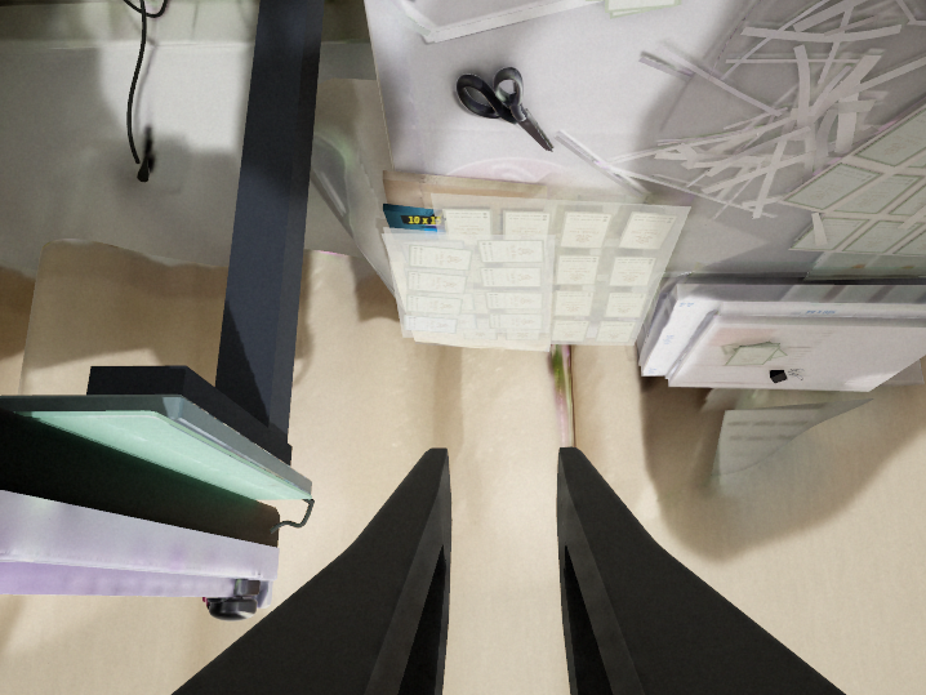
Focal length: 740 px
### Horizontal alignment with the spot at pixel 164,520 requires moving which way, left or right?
left

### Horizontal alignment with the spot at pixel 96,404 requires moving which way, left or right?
left

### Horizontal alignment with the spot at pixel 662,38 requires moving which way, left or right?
right

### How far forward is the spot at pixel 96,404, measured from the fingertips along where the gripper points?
212 mm

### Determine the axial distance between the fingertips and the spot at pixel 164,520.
249 mm

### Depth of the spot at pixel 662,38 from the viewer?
485 mm

